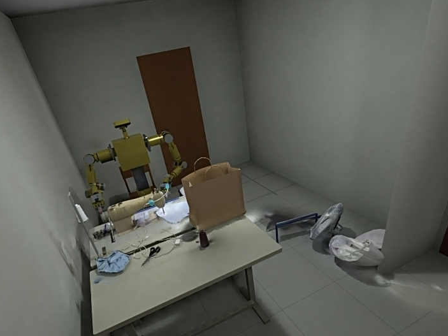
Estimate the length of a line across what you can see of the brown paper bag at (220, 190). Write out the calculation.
True size ≈ 43.1 cm
Opposite edges: (186, 197), (242, 186)
Size in the image = √((242 - 186)² + (197 - 186)²) = 57 px
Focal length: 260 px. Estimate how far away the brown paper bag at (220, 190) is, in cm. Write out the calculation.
Distance from the camera = focal length × true size / size in the image = 260 × 43.1 / 57 = 196.6 cm
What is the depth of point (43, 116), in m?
2.85
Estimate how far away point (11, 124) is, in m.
1.76
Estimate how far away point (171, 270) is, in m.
1.68
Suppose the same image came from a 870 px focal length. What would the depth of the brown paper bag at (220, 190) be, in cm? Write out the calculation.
Distance from the camera = focal length × true size / size in the image = 870 × 43.1 / 57 = 657.8 cm
